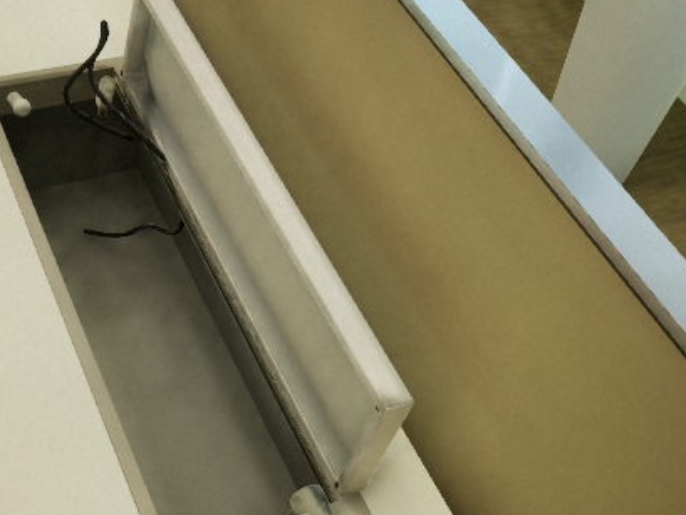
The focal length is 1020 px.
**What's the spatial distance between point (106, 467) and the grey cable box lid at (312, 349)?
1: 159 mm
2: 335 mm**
1

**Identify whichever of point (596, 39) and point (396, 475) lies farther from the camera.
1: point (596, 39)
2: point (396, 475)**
1

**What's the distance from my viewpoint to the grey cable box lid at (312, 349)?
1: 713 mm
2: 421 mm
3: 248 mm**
1

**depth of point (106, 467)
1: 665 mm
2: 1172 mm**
1

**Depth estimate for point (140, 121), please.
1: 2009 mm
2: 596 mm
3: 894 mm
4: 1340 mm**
3

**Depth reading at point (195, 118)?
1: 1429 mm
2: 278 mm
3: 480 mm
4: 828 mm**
4

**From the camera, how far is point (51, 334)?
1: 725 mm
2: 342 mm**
1

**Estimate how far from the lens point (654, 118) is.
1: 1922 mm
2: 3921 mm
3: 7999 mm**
1

